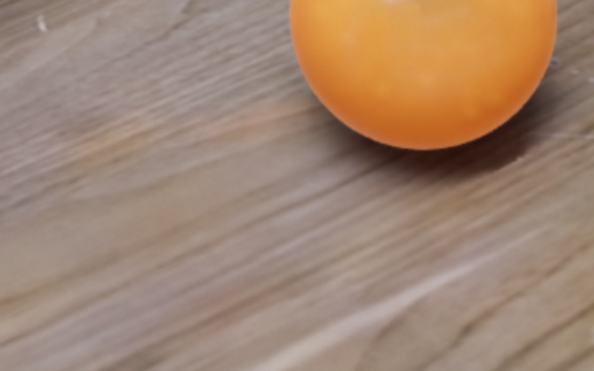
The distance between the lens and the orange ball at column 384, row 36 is 0.298 meters.
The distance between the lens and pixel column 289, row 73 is 0.383 meters.
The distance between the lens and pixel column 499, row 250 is 0.314 meters.
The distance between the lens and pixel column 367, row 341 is 0.298 meters.
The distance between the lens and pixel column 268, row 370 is 0.296 meters.
